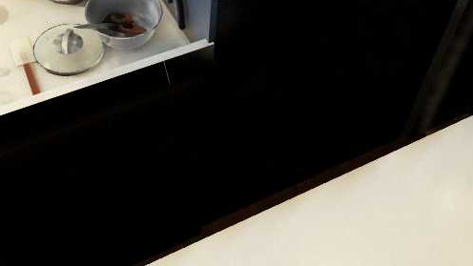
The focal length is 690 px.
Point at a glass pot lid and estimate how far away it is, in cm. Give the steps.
Position in the image: (60, 52)
Edges: (33, 50), (103, 50)
Size in pixels = 103 - 33 = 70 px
Real size ≈ 17.3 cm
Depth = focal length × real size / size in pixels = 690 × 17.3 / 70 = 170.5 cm
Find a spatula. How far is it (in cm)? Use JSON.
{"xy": [25, 50], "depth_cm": 175.1}
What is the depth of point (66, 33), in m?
1.721
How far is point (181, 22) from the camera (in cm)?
179.7
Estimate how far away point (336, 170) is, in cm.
270.1
